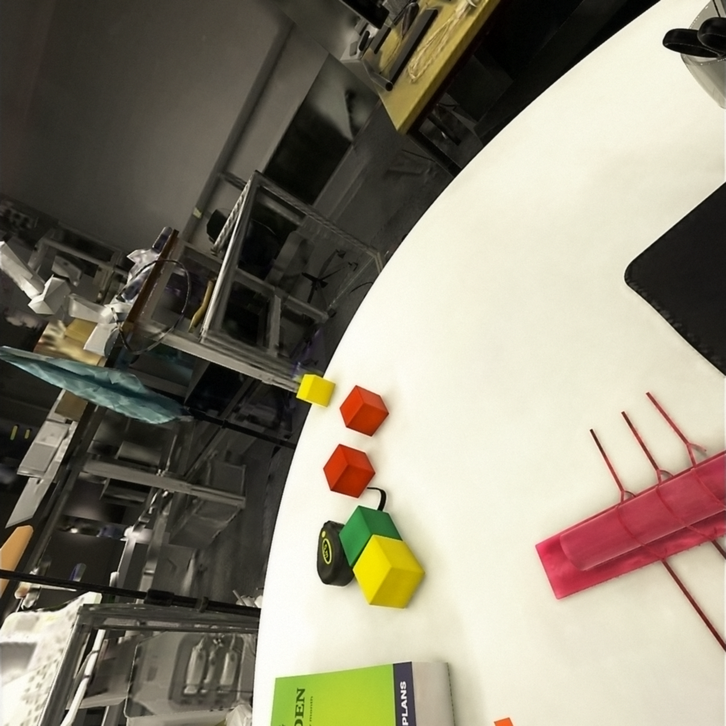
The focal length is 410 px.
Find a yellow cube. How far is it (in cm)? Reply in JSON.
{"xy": [385, 577], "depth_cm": 41.8}
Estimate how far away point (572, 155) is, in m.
0.505
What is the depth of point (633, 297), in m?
0.370
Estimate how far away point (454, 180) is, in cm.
72.6
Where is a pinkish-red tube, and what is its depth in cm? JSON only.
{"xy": [573, 554], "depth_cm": 30.1}
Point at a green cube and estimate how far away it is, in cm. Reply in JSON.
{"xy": [356, 543], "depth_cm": 47.6}
